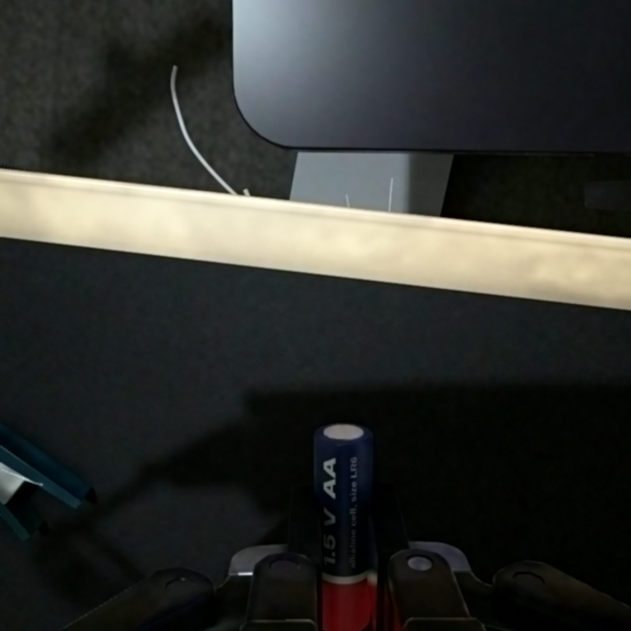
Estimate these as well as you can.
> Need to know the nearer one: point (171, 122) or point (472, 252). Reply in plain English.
It's point (472, 252).
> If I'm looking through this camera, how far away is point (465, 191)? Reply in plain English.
92.8 cm or so.
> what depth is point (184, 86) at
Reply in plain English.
It's 91.3 cm away.
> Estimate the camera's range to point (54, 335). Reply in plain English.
It's about 20.1 cm away.
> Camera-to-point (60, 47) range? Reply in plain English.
Approximately 90.8 cm.
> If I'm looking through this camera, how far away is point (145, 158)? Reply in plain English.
Roughly 93.2 cm from the viewpoint.
